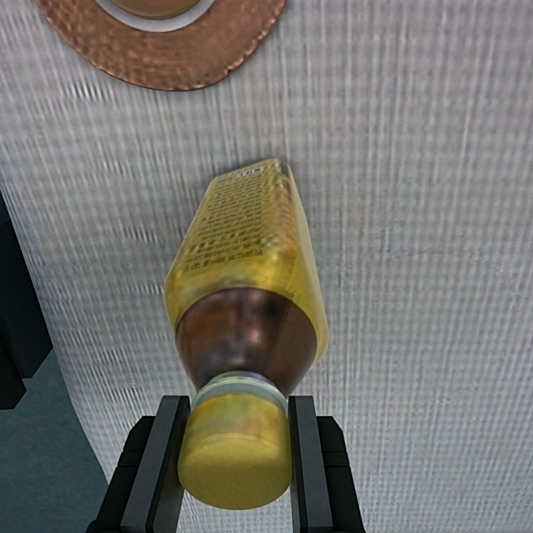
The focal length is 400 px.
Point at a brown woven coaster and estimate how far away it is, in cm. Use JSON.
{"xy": [108, 41], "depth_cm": 24.2}
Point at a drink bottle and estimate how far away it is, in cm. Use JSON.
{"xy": [255, 342], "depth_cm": 12.2}
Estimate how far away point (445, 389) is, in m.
0.391
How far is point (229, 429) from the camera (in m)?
0.096
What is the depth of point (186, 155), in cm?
28.1
